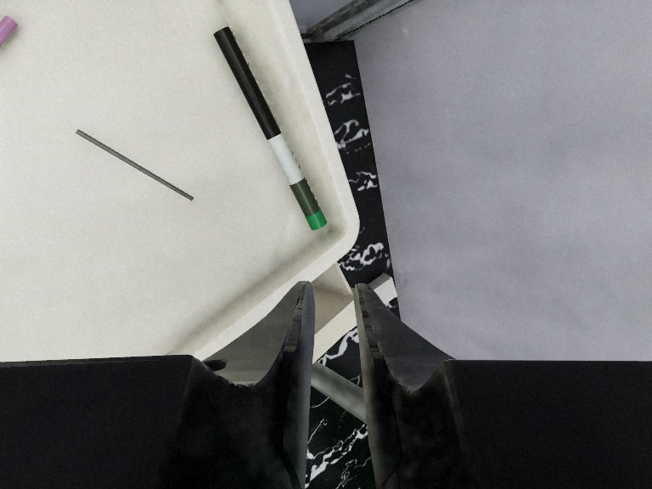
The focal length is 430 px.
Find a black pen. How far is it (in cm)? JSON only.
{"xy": [291, 171], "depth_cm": 23.6}
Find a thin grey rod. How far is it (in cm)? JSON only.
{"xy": [176, 188], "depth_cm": 20.8}
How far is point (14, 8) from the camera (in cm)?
17.1
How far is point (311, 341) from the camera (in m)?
0.142
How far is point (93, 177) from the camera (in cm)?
18.9
